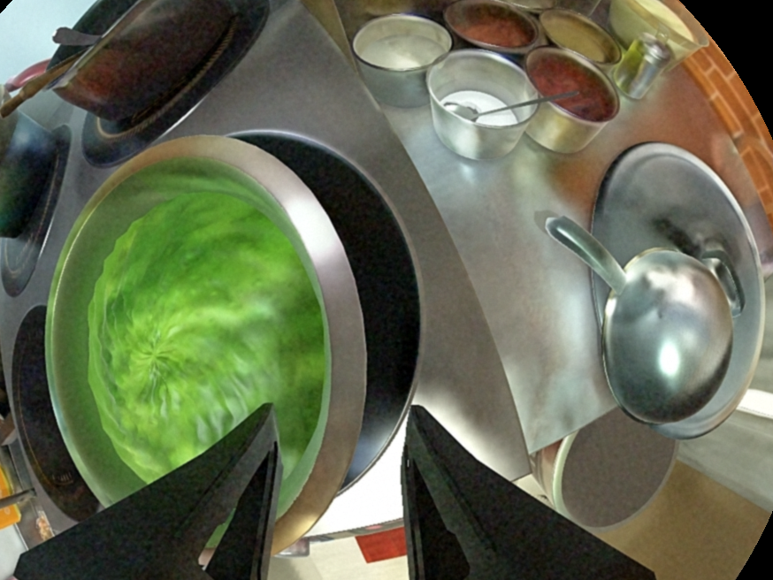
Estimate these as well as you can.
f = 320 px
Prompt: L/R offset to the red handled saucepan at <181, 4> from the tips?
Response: 141 mm left

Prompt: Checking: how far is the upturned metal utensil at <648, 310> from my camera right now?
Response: 208 mm

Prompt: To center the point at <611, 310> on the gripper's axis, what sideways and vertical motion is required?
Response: 279 mm right; 36 mm down

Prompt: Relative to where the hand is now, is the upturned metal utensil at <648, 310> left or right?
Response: Right

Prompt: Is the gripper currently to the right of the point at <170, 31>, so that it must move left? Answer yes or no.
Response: Yes

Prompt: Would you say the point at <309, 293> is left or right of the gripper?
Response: Left

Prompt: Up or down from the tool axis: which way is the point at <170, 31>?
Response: Up

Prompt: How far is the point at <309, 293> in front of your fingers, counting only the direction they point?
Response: 50 mm

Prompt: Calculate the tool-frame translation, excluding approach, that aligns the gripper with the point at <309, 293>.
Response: 13 mm left; 22 mm up

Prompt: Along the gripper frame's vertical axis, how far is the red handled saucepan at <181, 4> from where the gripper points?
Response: 244 mm up

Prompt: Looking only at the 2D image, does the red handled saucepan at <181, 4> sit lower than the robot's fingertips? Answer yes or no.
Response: No

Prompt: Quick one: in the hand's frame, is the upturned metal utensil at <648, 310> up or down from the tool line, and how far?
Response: 14 mm down

